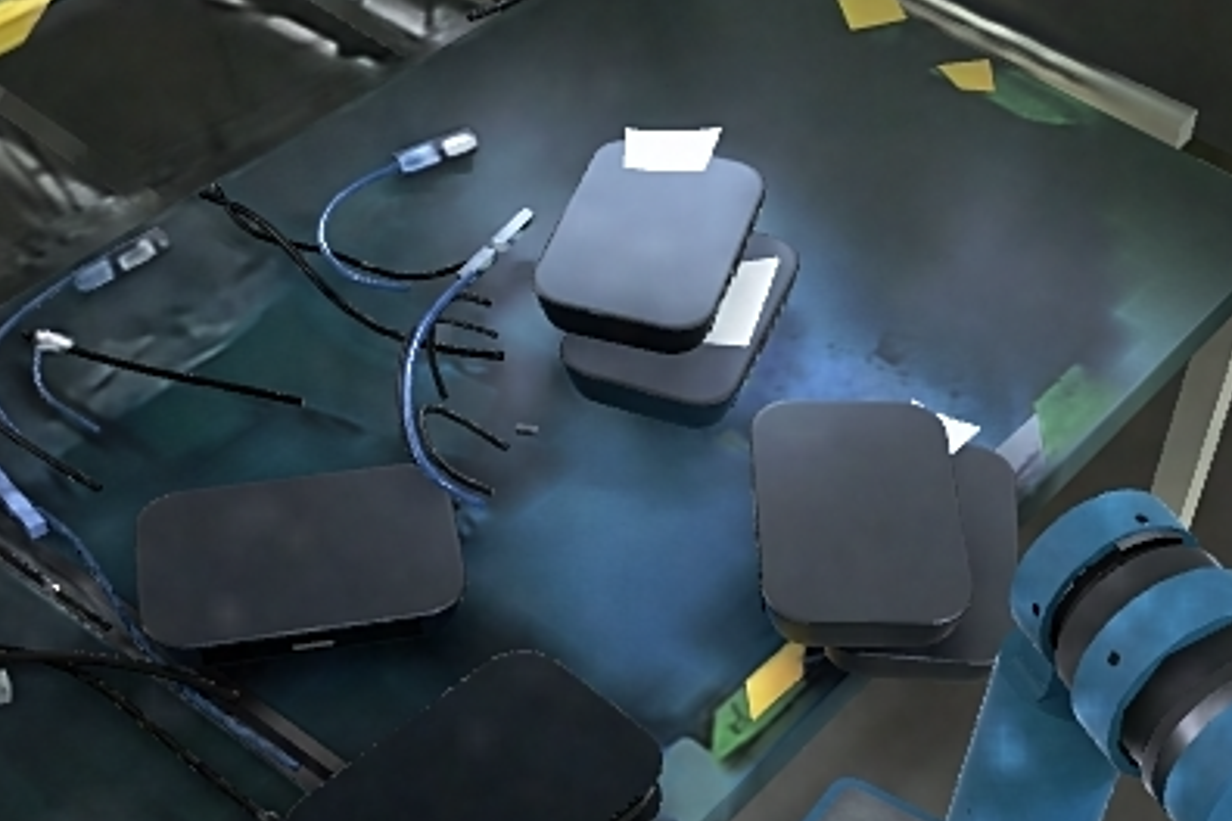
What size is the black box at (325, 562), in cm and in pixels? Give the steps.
Physical size ≈ 16.5 cm
Endpoints: (136, 586), (460, 546)
Apparent size = √((460 − 136)² + (586 − 546)²) = 326 px
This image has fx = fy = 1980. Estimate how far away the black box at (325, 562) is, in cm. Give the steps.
Distance from the camera = focal length × physical size ÷ apparent size = 1980 × 16.5 ÷ 326 = 100.2 cm
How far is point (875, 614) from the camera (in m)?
1.012
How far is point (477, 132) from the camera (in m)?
1.330
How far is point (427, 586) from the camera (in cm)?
103.4
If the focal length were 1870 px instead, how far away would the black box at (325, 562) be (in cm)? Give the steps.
Distance from the camera = focal length × physical size ÷ apparent size = 1870 × 16.5 ÷ 326 = 94.6 cm
